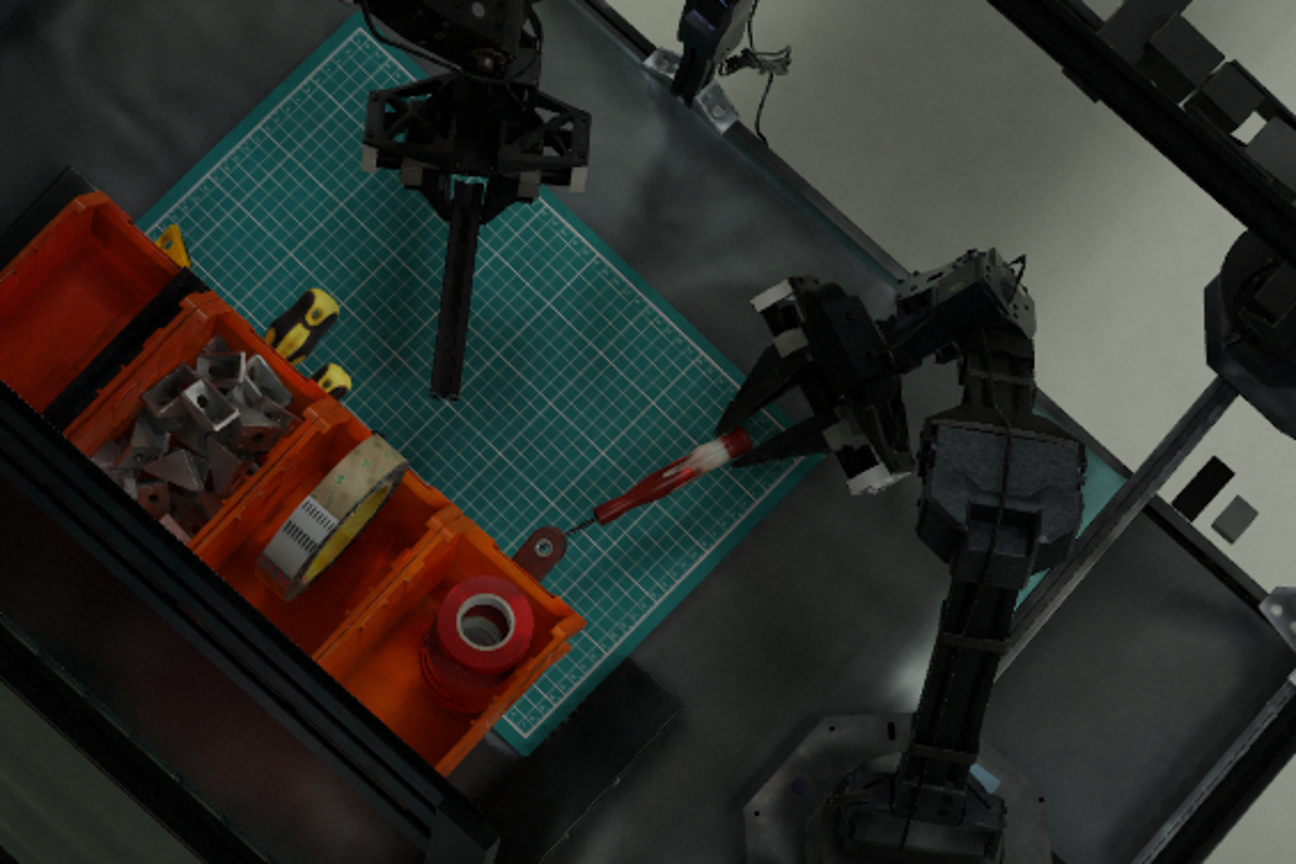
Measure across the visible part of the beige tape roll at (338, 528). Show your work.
True size: about 11.8 cm
Edge pixels: (268, 586), (395, 449)
Size in pixels = sqrt((395 - 268)^2 + (586 - 449)^2) = 187 px
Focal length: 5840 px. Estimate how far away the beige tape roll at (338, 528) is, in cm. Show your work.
Distance = focal length * true size / size in pixels = 5840 * 11.8 / 187 = 368.5 cm
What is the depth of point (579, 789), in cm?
392.4
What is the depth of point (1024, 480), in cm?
358.2
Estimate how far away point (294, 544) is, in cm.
363.0
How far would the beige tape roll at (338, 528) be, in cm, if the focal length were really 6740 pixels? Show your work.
Distance = focal length * true size / size in pixels = 6740 * 11.8 / 187 = 425.3 cm
